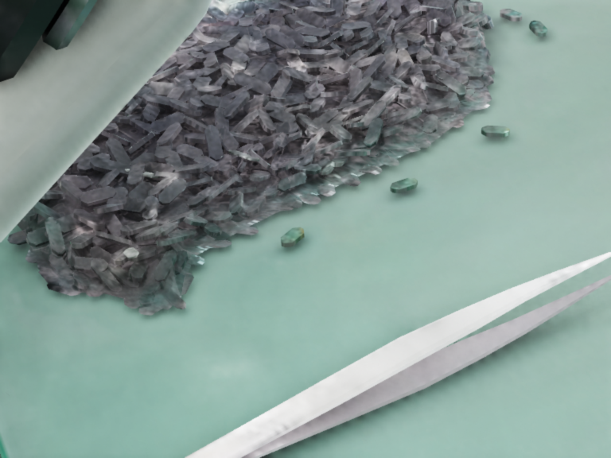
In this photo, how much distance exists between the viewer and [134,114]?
1.827 ft

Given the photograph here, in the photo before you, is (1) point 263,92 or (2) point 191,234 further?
(1) point 263,92

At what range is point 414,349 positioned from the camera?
46.9 cm

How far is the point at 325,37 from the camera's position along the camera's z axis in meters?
0.592

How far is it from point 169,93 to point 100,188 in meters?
0.046

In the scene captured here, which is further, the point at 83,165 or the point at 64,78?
the point at 83,165

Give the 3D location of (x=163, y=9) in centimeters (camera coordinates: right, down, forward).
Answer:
(-1.8, -2.8, 29.4)

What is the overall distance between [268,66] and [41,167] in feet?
0.927

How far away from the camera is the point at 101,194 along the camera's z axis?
528mm

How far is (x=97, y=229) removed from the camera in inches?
20.55

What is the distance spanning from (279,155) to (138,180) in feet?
0.123

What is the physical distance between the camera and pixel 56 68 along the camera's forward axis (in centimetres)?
28.8

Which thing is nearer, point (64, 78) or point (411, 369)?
point (64, 78)

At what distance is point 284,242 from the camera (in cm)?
52.2

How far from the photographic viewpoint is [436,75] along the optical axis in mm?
577

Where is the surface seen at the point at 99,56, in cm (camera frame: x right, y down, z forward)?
(-2.6, -2.2, 29.1)

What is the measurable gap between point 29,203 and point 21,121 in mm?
14
